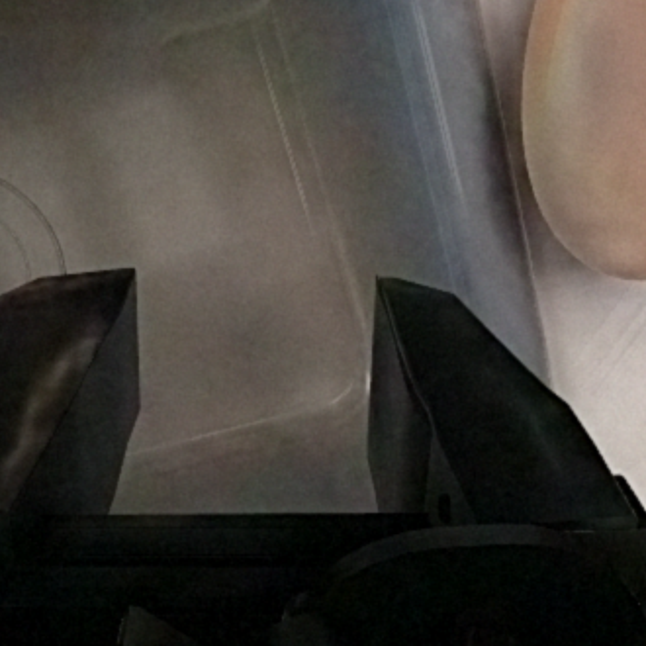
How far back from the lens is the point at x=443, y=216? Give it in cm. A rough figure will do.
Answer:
15
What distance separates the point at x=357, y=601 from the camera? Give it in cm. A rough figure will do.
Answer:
6
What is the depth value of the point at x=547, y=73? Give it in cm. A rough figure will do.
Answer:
12
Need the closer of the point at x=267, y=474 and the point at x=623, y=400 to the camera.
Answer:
point at x=623, y=400
